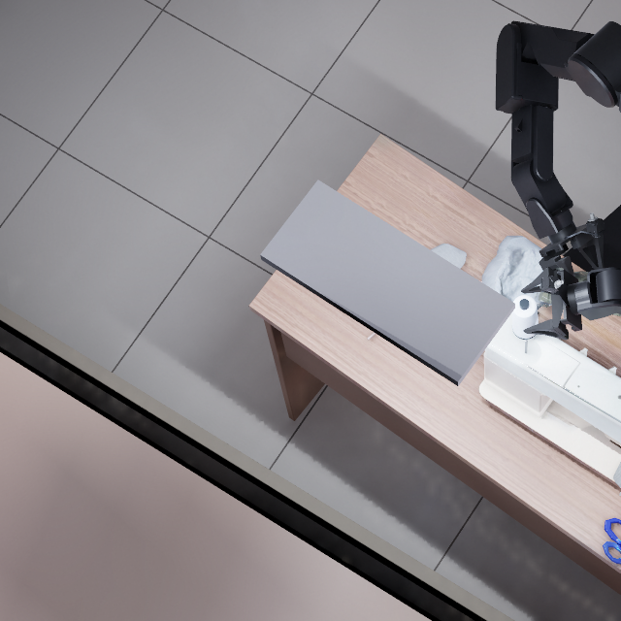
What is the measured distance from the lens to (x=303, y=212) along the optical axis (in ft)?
12.900

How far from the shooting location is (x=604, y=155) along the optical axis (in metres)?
5.689

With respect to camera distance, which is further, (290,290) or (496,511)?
(496,511)

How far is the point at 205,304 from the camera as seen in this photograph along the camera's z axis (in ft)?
18.460

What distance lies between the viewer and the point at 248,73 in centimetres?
584.3

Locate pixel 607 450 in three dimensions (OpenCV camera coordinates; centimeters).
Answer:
(57.6, 27.2, 458.6)

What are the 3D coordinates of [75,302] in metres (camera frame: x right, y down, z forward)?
(-0.562, -0.020, 5.654)

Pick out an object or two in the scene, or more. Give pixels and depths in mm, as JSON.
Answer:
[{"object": "blue handled scissors", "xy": [605, 544], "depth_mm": 4568}]

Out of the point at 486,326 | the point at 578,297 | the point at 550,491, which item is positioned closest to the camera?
the point at 486,326

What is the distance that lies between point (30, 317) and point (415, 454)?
984 mm

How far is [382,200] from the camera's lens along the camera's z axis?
16.010ft

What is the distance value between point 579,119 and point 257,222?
0.819 m

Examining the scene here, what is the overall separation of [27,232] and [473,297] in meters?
2.110

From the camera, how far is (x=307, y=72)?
583.2cm

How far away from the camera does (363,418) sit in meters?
5.491

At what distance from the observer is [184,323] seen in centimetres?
561.2

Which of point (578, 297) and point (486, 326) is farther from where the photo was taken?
point (578, 297)

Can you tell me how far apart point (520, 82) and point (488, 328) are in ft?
2.840
